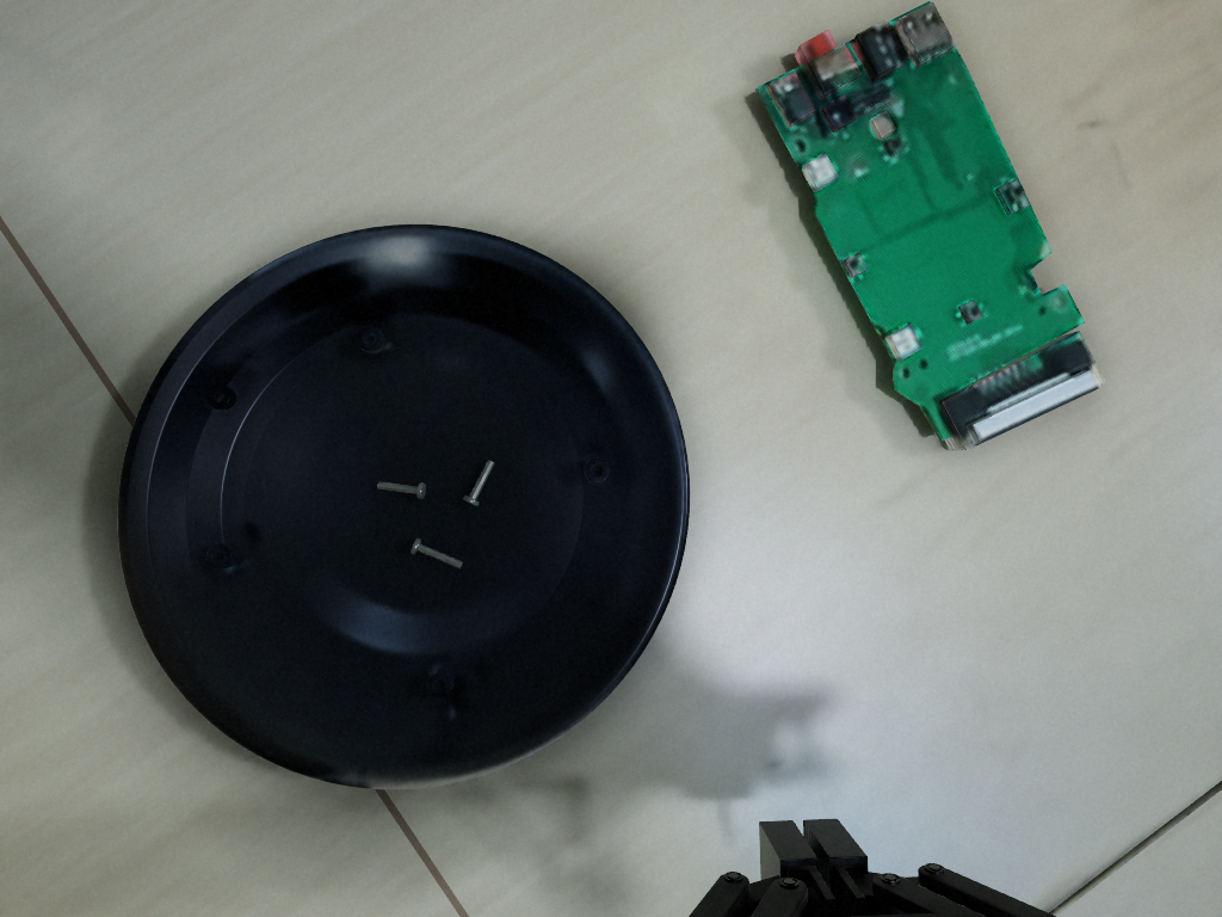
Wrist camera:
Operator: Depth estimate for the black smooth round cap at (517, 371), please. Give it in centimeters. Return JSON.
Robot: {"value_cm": 23.0}
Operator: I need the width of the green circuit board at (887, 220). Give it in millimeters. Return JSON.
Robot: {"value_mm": 57}
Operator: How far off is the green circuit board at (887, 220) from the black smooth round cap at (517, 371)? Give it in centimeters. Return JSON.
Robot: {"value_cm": 11.3}
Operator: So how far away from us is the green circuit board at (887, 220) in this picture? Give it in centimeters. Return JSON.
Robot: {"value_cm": 23.0}
